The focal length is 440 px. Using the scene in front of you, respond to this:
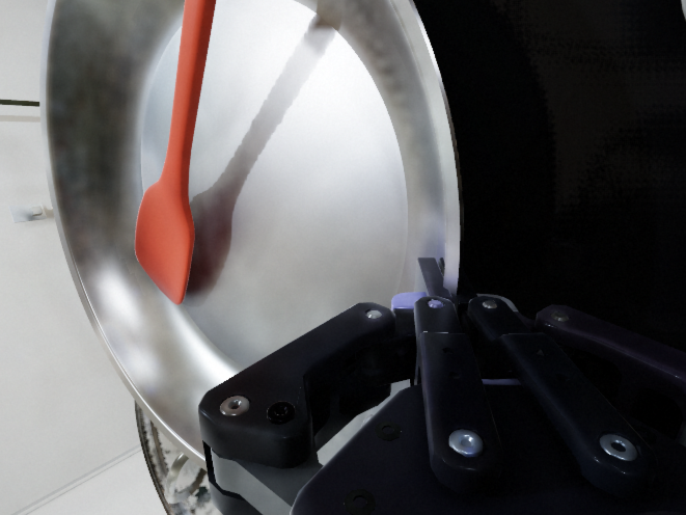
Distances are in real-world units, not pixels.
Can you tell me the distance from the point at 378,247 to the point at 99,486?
172.8 centimetres

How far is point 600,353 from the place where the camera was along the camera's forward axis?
0.363ft

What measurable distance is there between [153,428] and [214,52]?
50.6cm

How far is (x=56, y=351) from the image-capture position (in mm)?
1752

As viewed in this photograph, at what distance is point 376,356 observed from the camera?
0.121m

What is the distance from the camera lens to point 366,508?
7.0cm

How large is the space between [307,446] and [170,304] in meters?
0.278

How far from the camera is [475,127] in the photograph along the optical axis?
18.4cm

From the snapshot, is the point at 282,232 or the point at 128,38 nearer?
the point at 282,232

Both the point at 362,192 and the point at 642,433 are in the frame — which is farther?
the point at 362,192

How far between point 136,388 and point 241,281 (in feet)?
0.376

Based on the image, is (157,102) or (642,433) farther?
(157,102)

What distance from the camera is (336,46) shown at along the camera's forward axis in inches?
7.82

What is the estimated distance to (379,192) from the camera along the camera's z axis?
201 mm

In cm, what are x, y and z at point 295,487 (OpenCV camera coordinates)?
(-0.9, 4.2, 8.0)

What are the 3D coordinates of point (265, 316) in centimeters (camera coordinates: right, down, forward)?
(-4.8, 3.6, 27.2)

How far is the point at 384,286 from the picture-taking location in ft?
0.693
